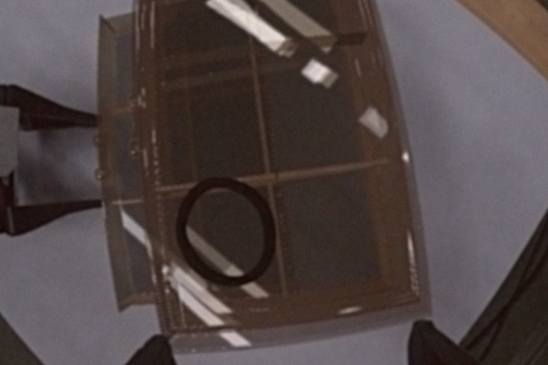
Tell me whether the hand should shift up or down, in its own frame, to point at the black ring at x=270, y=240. down
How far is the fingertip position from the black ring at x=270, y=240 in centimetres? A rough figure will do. 7 centimetres
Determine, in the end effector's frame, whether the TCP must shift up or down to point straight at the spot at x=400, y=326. down
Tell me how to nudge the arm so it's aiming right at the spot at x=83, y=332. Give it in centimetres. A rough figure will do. left: 16 centimetres, down: 16 centimetres
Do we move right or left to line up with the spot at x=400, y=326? right
